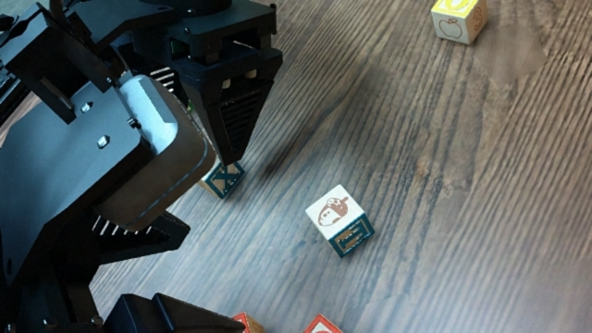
**Question:** Okay, the point at (30, 141) versus the block @ (336, 220): which one's closer to the camera?
**Answer:** The point at (30, 141).

**Question:** Can you see whether the point at (65, 195) or the point at (29, 120) is farther from the camera?
**Answer:** The point at (29, 120).

**Question:** Quick one: depth of the point at (191, 264) (millimetres)?
**Answer:** 423 millimetres.

